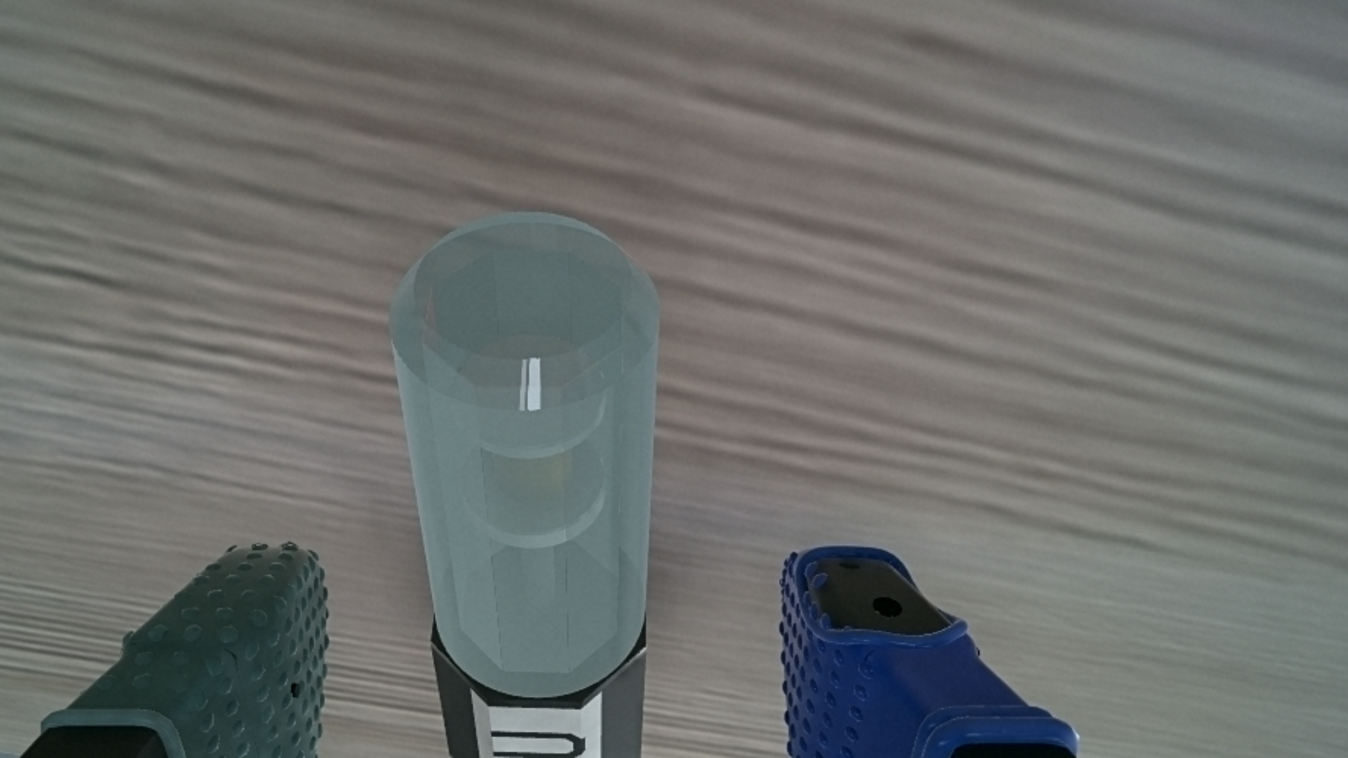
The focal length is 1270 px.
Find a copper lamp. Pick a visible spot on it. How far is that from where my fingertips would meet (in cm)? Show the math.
Where the fingertips would meet: pixel (554, 569), depth: about 13.4 cm
Copper lamp: pixel (519, 361), depth: about 12.0 cm
Forward = object depth - fingertip depth = 12.0 - 13.4 = -1.4 cm
Right of the fingertips: about -0.3 cm
Down from the fingertips: about -2.2 cm
Straight-line distance = sqrt(forward^2 + right^2 + down^2) = sqrt((-1.4)^2 + (-0.3)^2 + (-2.2)^2) = 2.6 cm
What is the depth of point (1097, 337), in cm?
15.0
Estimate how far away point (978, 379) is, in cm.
15.6
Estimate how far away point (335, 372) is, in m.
0.16
